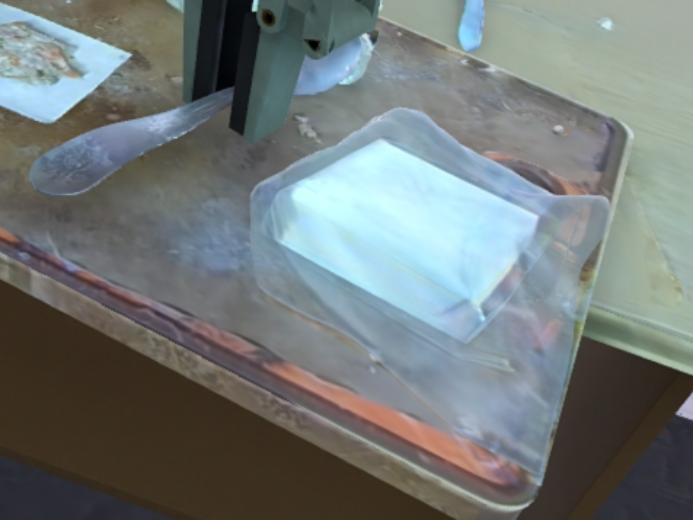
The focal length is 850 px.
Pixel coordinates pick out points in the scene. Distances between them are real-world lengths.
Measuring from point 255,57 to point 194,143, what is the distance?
0.057 m

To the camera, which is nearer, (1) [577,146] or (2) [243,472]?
(1) [577,146]

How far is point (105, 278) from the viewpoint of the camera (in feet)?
0.918

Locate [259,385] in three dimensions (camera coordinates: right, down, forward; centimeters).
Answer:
(-2.7, 3.9, 26.1)

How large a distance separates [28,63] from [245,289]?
14.8cm

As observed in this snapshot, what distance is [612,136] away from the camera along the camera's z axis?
471 millimetres

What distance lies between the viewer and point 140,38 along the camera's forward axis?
0.411m

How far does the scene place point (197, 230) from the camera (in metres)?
0.312

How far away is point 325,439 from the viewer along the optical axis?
26.2 cm

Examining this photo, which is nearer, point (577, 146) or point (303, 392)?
point (303, 392)

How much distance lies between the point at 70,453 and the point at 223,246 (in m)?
0.641

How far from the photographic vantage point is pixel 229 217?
32.3 cm

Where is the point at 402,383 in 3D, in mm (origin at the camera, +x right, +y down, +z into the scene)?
(18, 41, 281)

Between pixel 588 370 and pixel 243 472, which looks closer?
pixel 588 370

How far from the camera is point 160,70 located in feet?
1.289

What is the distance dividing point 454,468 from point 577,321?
0.331 ft

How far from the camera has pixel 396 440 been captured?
26.1 centimetres
